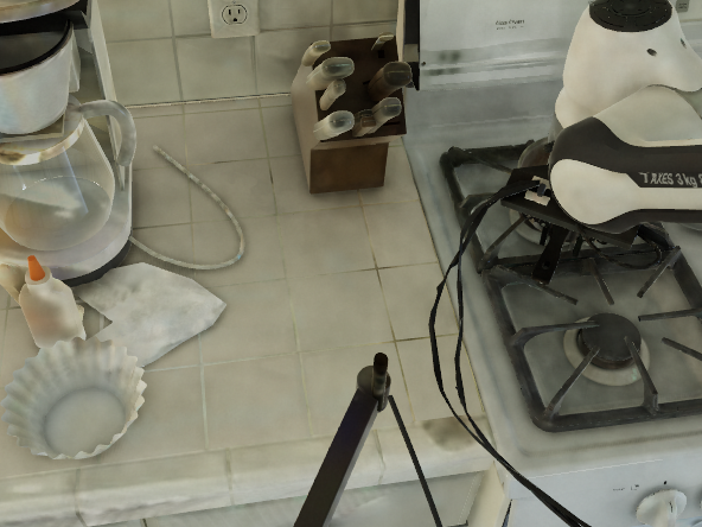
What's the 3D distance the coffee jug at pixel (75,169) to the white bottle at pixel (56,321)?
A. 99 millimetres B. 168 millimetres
B
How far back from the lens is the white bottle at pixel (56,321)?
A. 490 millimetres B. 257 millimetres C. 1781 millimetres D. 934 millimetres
D
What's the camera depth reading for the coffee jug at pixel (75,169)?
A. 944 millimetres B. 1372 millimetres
A
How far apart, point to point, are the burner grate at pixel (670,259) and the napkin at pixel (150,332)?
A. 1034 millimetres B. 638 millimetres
B
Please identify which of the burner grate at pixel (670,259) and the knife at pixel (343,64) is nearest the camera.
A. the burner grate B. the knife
B
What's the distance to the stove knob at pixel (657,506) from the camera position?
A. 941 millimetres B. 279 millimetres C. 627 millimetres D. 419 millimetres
A
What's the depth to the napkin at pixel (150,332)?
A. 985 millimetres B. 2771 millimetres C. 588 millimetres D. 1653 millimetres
A
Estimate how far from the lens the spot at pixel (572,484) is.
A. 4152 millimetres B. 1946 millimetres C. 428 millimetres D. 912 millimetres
D
